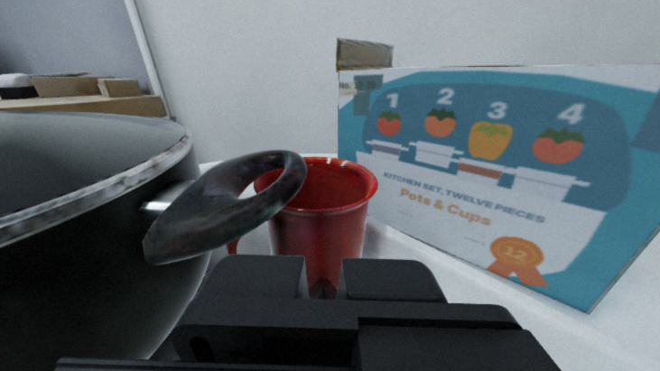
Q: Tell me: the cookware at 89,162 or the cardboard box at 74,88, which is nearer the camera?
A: the cookware
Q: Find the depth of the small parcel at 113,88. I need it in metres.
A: 0.702 m
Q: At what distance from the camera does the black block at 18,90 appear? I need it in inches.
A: 24.4 in
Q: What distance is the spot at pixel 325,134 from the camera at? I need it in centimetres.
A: 67.7 cm
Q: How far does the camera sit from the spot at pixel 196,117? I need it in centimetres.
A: 83.0 cm
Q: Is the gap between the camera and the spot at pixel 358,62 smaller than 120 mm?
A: no
